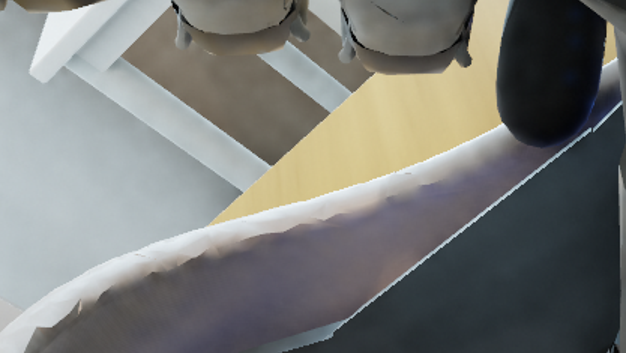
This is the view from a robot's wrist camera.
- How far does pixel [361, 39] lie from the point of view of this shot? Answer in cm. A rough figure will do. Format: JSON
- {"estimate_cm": 10}
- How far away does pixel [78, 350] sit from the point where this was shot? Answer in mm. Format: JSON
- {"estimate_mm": 161}
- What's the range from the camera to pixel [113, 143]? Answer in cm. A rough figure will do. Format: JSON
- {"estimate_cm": 190}
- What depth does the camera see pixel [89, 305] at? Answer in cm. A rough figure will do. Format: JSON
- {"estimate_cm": 15}
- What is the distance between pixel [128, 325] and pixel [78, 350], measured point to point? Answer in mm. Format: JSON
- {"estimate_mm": 8}
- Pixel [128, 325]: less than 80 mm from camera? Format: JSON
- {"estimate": false}
